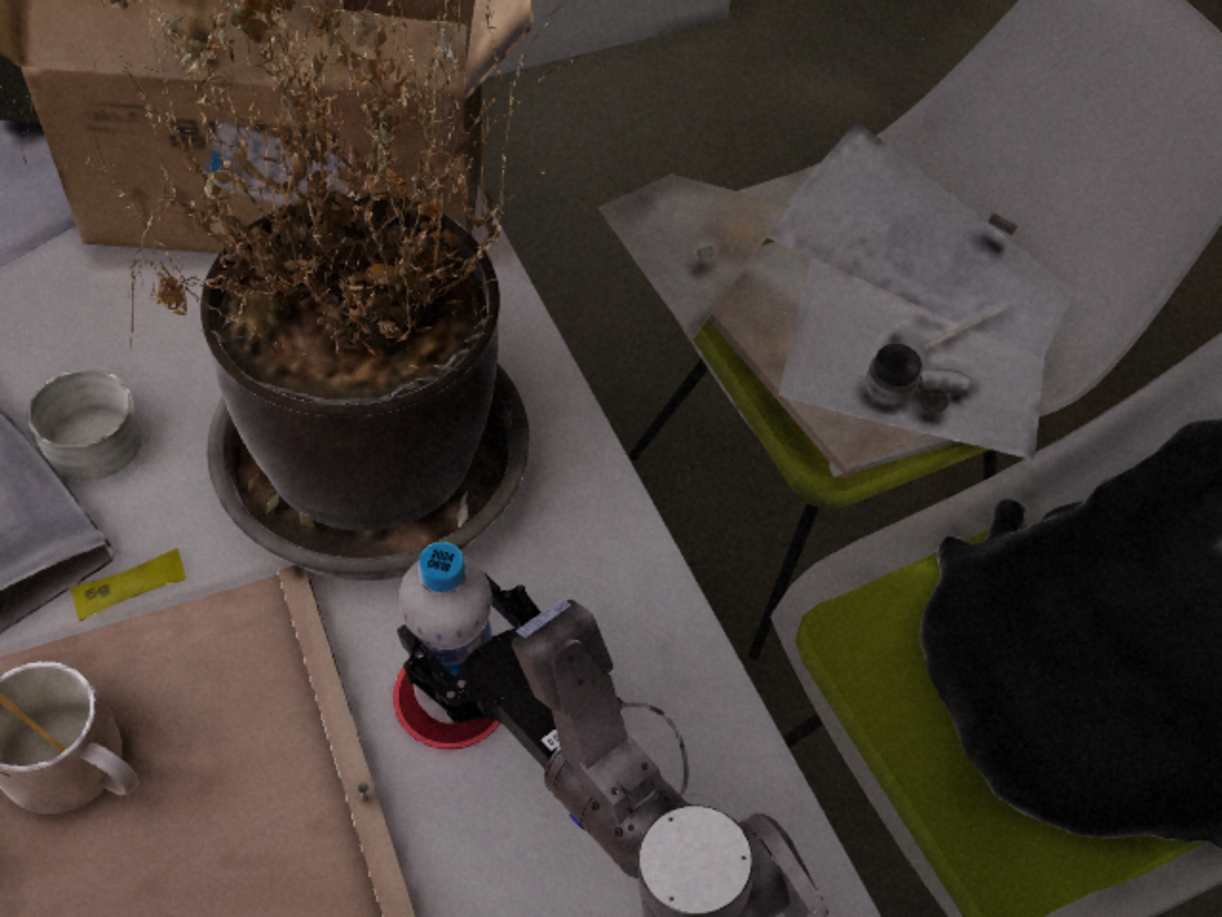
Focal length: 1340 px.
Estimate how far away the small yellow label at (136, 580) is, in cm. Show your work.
True size ≈ 8.8 cm
Endpoints: (74, 604), (182, 564)
Size in the image = √((182 - 74)² + (604 - 564)²) = 115 px
Depth = focal length × true size / size in the image = 1340 × 8.8 / 115 = 102.5 cm
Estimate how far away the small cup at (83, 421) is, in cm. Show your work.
True size ≈ 9.7 cm
Endpoints: (67, 372), (103, 479)
Size in the image = √((103 - 67)² + (479 - 372)²) = 113 px
Depth = focal length × true size / size in the image = 1340 × 9.7 / 113 = 115.0 cm
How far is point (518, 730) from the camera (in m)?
0.867
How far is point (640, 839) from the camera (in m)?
0.792
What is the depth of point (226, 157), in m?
1.204
